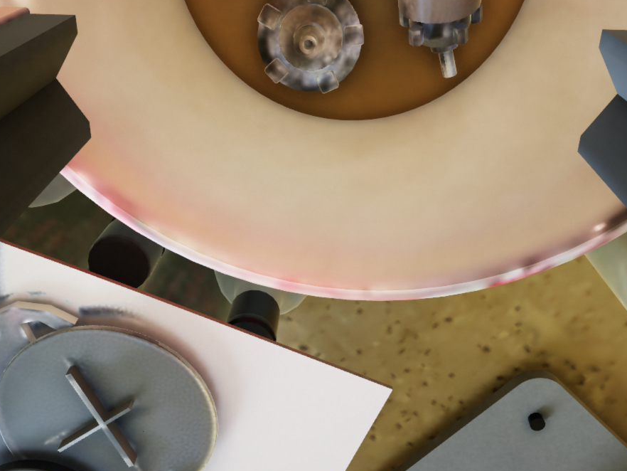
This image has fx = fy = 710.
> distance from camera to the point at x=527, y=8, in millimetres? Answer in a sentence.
The range from the camera to the point at x=527, y=8 is 261 millimetres.
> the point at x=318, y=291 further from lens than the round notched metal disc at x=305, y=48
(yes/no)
No
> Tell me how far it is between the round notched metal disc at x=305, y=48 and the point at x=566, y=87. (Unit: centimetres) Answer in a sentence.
The real-world distance between the round notched metal disc at x=305, y=48 and the point at x=566, y=87 is approximately 8.5 centimetres.
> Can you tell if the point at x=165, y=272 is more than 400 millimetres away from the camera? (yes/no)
Yes
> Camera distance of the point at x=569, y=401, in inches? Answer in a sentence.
The z-distance from the camera to the point at x=569, y=401 is 28.7 inches.
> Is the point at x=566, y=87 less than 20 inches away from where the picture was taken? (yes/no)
Yes
